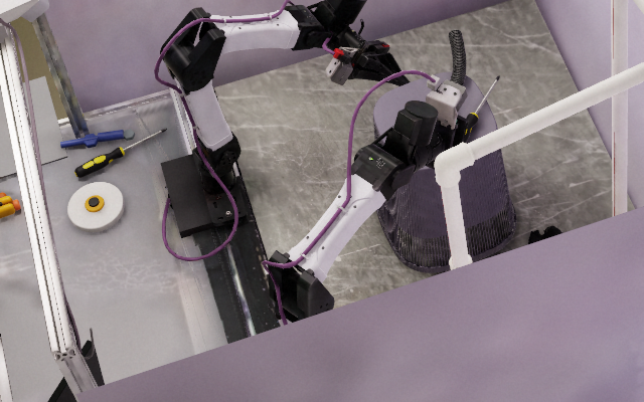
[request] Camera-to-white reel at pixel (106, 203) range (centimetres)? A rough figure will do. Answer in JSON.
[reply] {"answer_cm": 364}
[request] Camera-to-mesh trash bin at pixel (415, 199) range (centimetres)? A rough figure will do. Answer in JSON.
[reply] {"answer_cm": 331}
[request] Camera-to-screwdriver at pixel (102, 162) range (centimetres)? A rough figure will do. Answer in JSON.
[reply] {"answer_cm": 370}
